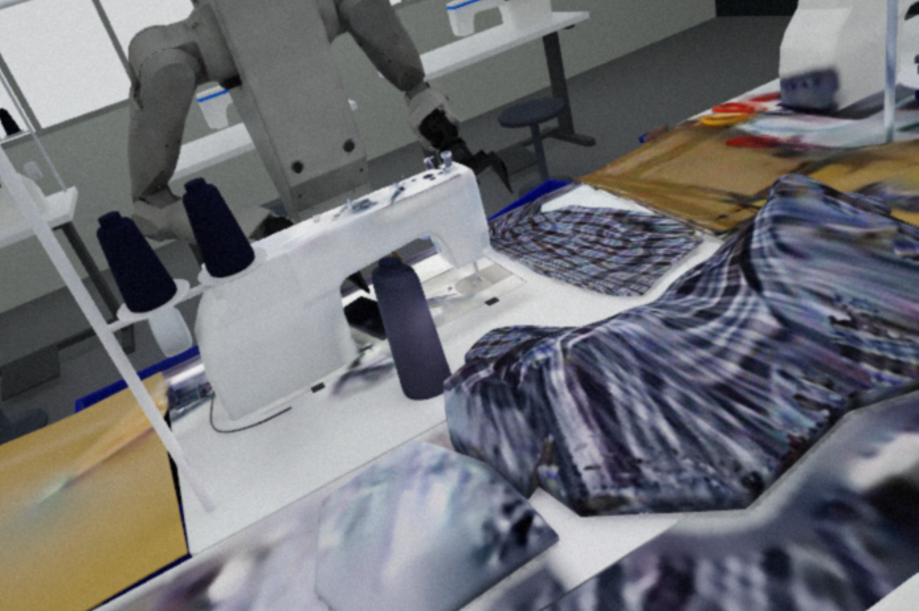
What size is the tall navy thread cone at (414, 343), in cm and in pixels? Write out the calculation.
Real span: about 23.7 cm
Edge pixels: (385, 258), (432, 397)
Span in pixels = sqrt((432 - 385)^2 + (397 - 258)^2) = 147 px
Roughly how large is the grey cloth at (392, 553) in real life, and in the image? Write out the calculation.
Real span: about 25.5 cm
Edge pixels: (324, 601), (502, 477)
Span in pixels = sqrt((502 - 324)^2 + (601 - 477)^2) = 217 px
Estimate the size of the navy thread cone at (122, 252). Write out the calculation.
Real span: about 12.4 cm
Edge pixels: (99, 217), (158, 306)
Span in pixels = sqrt((158 - 99)^2 + (306 - 217)^2) = 107 px
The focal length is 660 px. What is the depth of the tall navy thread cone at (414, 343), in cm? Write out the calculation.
Depth = focal length * real span / span in pixels = 660 * 23.7 / 147 = 106.4 cm
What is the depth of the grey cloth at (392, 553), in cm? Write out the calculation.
Depth = focal length * real span / span in pixels = 660 * 25.5 / 217 = 77.6 cm
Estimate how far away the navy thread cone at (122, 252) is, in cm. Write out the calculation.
Depth = focal length * real span / span in pixels = 660 * 12.4 / 107 = 76.5 cm
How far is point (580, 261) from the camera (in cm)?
124.2
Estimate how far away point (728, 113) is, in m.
1.644
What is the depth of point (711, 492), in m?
0.715
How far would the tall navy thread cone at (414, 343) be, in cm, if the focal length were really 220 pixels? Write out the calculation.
Depth = focal length * real span / span in pixels = 220 * 23.7 / 147 = 35.5 cm
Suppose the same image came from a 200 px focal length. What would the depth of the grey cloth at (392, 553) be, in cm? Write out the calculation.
Depth = focal length * real span / span in pixels = 200 * 25.5 / 217 = 23.5 cm
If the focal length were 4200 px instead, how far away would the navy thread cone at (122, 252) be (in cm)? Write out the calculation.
Depth = focal length * real span / span in pixels = 4200 * 12.4 / 107 = 486.7 cm
